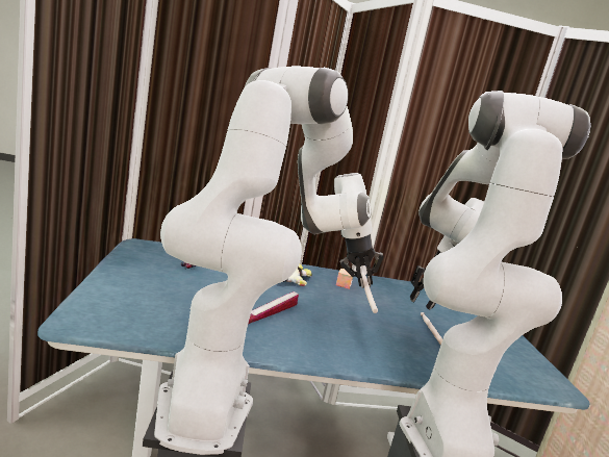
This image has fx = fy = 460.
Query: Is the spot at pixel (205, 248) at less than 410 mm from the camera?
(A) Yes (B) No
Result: (B)
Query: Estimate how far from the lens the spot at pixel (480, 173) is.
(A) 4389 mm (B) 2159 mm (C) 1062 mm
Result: (C)
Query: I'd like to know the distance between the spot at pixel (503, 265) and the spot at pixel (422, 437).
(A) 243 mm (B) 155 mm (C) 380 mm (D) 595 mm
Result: (C)
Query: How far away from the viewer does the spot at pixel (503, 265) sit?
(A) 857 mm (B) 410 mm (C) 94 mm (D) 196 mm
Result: (A)
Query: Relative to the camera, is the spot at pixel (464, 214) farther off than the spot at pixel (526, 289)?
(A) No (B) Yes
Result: (B)
